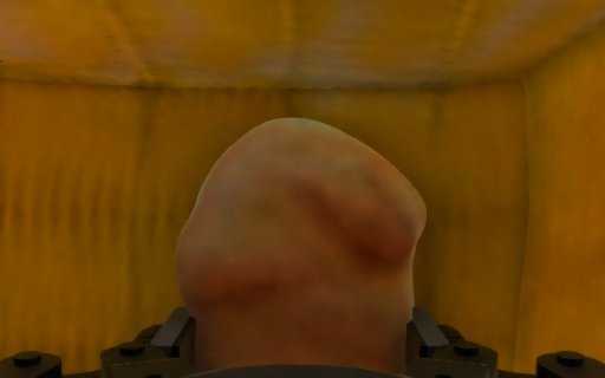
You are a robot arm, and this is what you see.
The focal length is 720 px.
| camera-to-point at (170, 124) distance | 0.209 m |
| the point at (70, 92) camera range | 0.209 m |
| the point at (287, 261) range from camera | 0.157 m |
